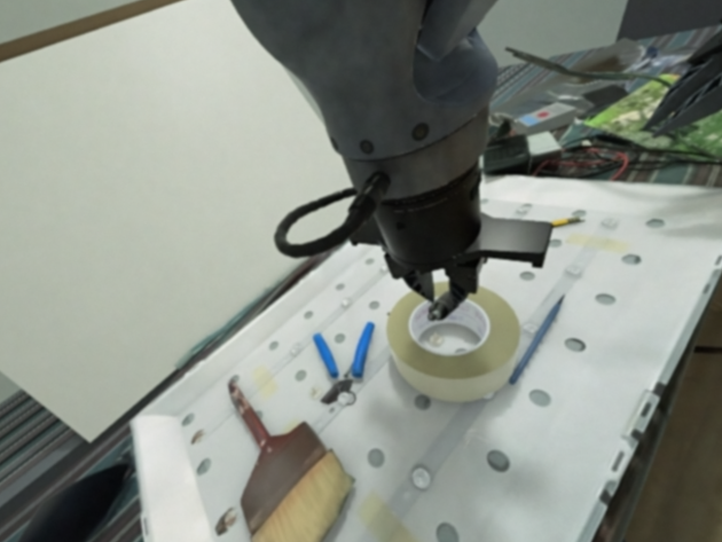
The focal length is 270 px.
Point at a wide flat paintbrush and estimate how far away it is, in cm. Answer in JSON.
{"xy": [280, 505], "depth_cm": 25.3}
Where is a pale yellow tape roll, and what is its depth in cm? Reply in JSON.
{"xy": [467, 376], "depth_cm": 25.1}
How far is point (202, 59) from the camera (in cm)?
53.0
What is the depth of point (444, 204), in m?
0.147
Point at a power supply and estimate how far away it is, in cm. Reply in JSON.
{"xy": [524, 148], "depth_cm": 50.8}
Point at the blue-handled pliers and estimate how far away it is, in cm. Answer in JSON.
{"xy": [340, 386], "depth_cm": 33.8}
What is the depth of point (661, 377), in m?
0.229
